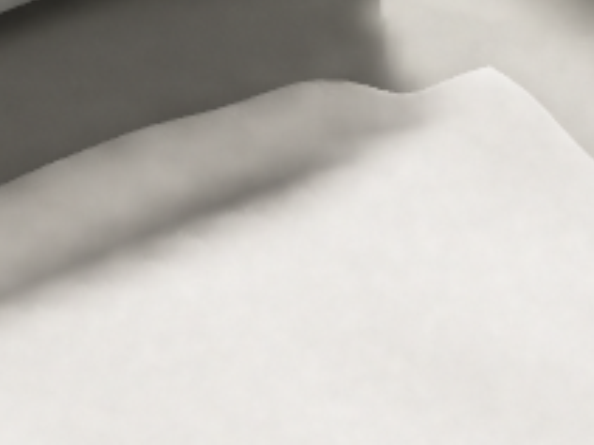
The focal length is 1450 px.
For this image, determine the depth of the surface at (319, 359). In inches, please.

Approximately 13.9 in.

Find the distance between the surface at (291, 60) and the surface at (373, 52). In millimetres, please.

Somewhere around 25 mm.

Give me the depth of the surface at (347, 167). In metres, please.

About 0.400 m.

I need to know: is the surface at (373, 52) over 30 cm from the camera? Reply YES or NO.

YES

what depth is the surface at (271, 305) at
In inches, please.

About 14.3 in from the camera.

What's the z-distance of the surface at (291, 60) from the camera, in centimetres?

About 43.7 cm.

